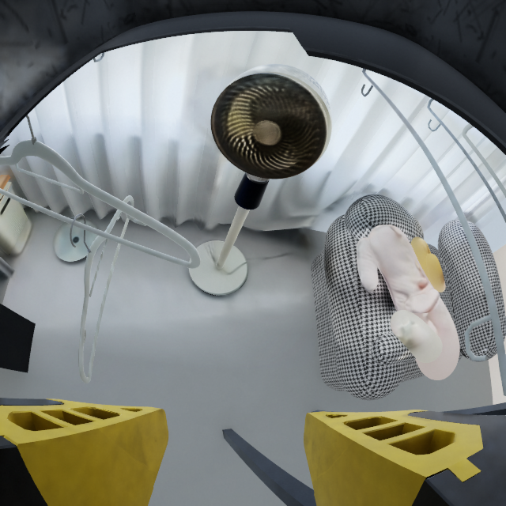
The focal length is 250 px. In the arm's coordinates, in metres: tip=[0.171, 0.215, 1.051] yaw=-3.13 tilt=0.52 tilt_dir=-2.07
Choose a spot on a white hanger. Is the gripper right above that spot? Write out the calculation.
White hanger: at (82, 332)
Where the gripper would land: (185, 384)
Offset right in the image ≈ -0.188 m
Offset up in the image ≈ 0.069 m
Image right, in the arm's axes = (cos(yaw), sin(yaw)) = (cos(-3.13), sin(-3.13)) = (-1.000, -0.012)
Image up, in the arm's axes = (-sin(yaw), cos(yaw)) = (0.012, -1.000)
Move = offset right × image right + offset up × image up = -0.188 × (-1.000, -0.012) + 0.069 × (0.012, -1.000) = (0.189, -0.067) m
New position = tip + move = (0.171, 0.215) + (0.189, -0.067) = (0.360, 0.148) m
Length of the move = √(0.189² + (-0.067)²) = 0.201 m
Lined up (within 0.02 m)? 0.201 ≥ 0.02, so no
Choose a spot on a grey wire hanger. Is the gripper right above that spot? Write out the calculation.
Grey wire hanger: at (464, 222)
Where the gripper would land: (185, 384)
Offset right in the image ≈ 0.153 m
Offset up in the image ≈ 0.100 m
Image right, in the arm's axes = (cos(yaw), sin(yaw)) = (cos(-3.13), sin(-3.13)) = (-1.000, -0.012)
Image up, in the arm's axes = (-sin(yaw), cos(yaw)) = (0.012, -1.000)
Move = offset right × image right + offset up × image up = 0.153 × (-1.000, -0.012) + 0.100 × (0.012, -1.000) = (-0.152, -0.102) m
New position = tip + move = (0.171, 0.215) + (-0.152, -0.102) = (0.019, 0.113) m
Length of the move = √((-0.152)² + (-0.102)²) = 0.183 m
Lined up (within 0.02 m)? 0.183 ≥ 0.02, so no
